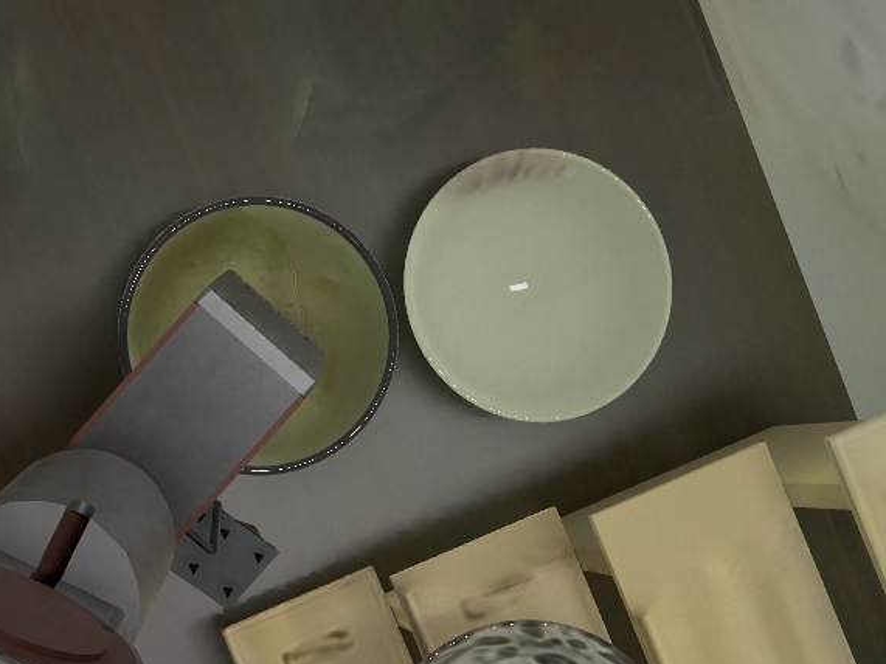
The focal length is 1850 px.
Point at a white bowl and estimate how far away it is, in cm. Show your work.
Position in the image: (567, 328)
Edges: (537, 148), (537, 421)
Size in the image = 421 - 148 = 273 px
True size ≈ 11.4 cm
Distance = focal length * true size / size in the image = 1850 * 11.4 / 273 = 77.3 cm
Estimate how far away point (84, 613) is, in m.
0.426
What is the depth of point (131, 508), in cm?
48.4
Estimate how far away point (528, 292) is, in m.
0.821
